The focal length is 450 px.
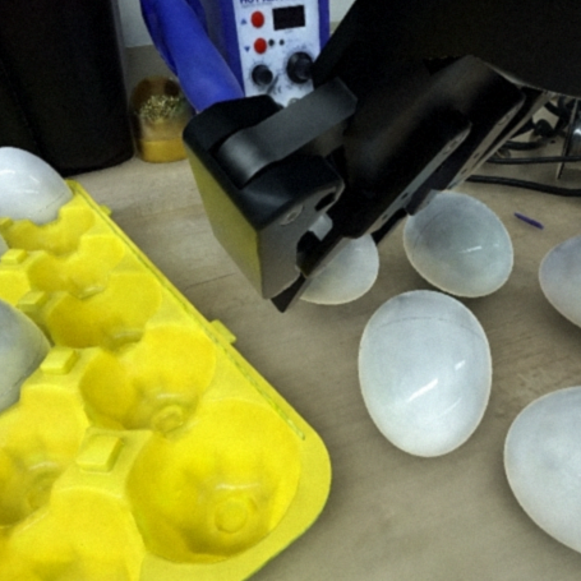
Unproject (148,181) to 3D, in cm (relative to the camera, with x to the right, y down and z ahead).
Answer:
(-12.4, -9.4, 39.1)

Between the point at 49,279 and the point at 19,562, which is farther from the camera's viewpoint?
the point at 49,279

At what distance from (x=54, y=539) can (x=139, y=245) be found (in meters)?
0.20

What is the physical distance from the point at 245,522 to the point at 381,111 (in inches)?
4.70

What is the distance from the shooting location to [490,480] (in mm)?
144

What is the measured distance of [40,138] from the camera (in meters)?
0.39

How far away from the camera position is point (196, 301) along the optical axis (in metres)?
0.24

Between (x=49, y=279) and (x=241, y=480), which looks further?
(x=49, y=279)

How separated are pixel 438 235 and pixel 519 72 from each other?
0.14 m

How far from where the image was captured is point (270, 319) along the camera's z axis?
0.22 m

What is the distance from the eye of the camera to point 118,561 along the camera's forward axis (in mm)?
123

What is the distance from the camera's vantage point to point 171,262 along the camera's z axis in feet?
0.90

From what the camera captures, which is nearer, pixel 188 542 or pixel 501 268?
pixel 188 542

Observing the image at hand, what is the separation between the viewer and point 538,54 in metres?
0.07

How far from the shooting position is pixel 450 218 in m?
0.20

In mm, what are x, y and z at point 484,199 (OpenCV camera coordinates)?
(135, -63, 311)

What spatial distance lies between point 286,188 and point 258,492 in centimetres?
10.2
